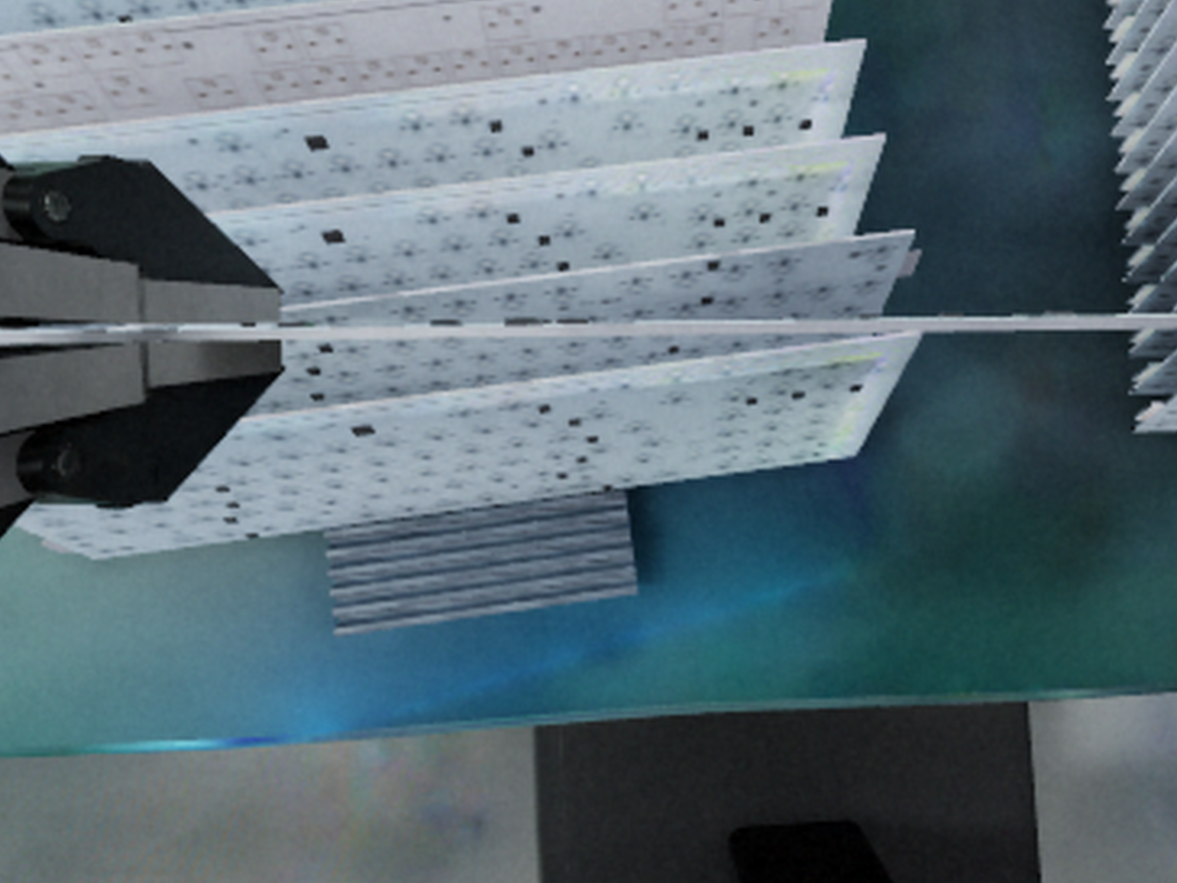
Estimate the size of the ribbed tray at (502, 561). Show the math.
Real size: about 14.4 cm
Edges: (336, 581), (629, 541)
Size in the image = sqrt((629 - 336)^2 + (581 - 541)^2) = 296 px
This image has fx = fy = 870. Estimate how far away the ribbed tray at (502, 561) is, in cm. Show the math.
Distance = focal length * real size / size in the image = 870 * 14.4 / 296 = 42.3 cm
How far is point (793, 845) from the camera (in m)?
0.910
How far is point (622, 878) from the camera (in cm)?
95.1
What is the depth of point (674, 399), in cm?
34.2
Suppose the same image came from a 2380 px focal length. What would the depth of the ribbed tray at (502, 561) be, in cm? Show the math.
Distance = focal length * real size / size in the image = 2380 * 14.4 / 296 = 115.8 cm
